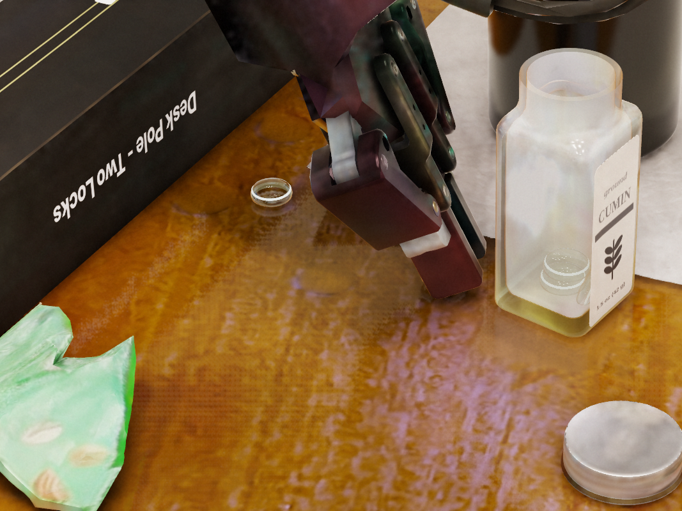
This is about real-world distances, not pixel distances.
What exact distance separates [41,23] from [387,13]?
0.527ft

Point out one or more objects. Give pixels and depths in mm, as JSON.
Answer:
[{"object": "bottle lid", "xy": [643, 444], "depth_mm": 800}, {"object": "glass gem", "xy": [273, 192], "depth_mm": 948}]

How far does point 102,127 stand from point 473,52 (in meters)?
0.213

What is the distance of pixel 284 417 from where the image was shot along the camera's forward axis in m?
0.839

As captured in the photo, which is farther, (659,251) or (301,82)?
(659,251)

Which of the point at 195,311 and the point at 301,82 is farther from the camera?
the point at 195,311

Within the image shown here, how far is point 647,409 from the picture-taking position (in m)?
0.816

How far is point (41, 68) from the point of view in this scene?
918 mm

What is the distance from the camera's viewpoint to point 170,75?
940 millimetres

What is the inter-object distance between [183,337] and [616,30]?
21.5 centimetres

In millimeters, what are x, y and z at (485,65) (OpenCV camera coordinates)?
(65, -86, 1036)

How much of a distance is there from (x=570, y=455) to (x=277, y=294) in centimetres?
15.7

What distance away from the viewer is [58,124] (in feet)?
2.903

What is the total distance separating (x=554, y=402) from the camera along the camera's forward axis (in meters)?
0.842

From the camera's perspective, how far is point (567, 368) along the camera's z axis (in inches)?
33.76

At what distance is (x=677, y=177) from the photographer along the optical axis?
3.142 ft

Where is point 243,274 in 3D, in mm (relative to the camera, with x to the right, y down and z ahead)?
(-39, 8, 913)

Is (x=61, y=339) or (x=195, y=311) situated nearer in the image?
(x=61, y=339)
